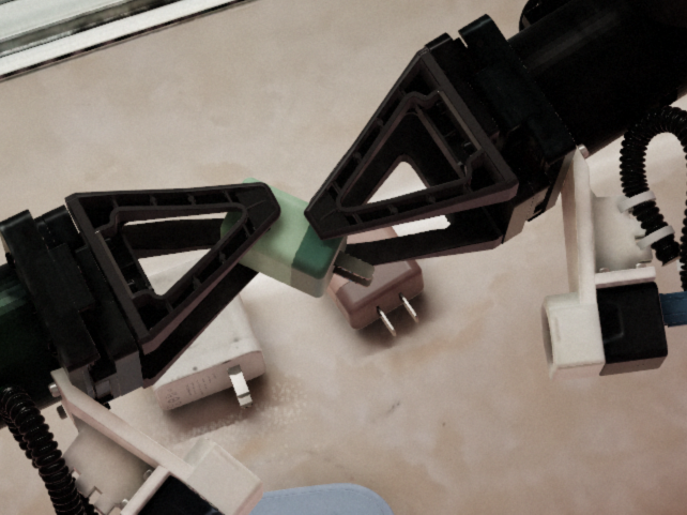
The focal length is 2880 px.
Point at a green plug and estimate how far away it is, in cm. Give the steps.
Location: (305, 252)
Edges: (268, 230), (373, 278)
Apparent size = √((373 − 268)² + (278 − 230)²) = 115 px
True size ≈ 4.6 cm
Depth = focal length × true size ÷ apparent size = 2880 × 4.6 ÷ 115 = 115.2 cm
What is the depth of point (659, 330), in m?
1.135
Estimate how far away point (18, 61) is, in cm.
146.0
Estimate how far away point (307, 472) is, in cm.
135.2
